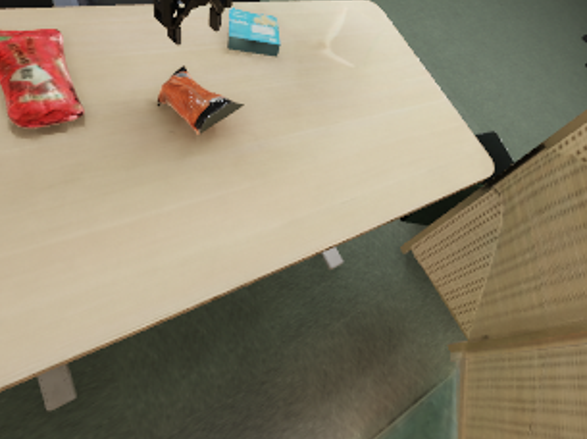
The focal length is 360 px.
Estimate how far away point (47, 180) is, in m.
0.582
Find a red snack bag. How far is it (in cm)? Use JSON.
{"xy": [39, 58], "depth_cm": 64.5}
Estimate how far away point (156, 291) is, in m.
0.560
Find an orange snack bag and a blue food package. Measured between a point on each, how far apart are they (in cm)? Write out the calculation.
Orange snack bag: pixel (191, 101), depth: about 66.3 cm
Blue food package: pixel (245, 33), depth: about 83.7 cm
Difference in the image plane: about 21.4 cm
Depth difference = 83.7 - 66.3 = 17.4 cm
Total distance = sqrt(difference in the image plane^2 + depth difference^2) = sqrt(21.4^2 + 17.4^2) = 27.6 cm
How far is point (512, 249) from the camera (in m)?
1.119
